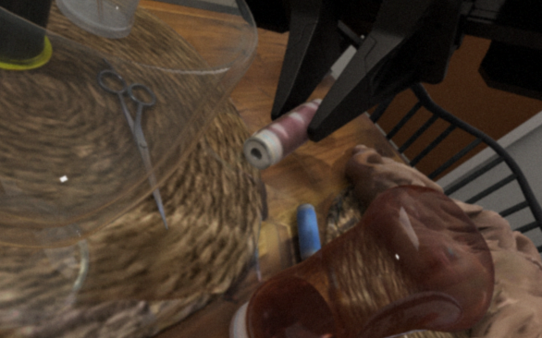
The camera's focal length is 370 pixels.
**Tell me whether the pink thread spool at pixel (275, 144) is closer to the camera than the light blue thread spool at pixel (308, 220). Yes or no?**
Yes.

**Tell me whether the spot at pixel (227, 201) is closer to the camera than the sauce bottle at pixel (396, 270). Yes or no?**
No.

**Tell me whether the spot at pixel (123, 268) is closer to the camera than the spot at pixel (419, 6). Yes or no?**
No.

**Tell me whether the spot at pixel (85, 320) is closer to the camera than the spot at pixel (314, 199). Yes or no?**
Yes.

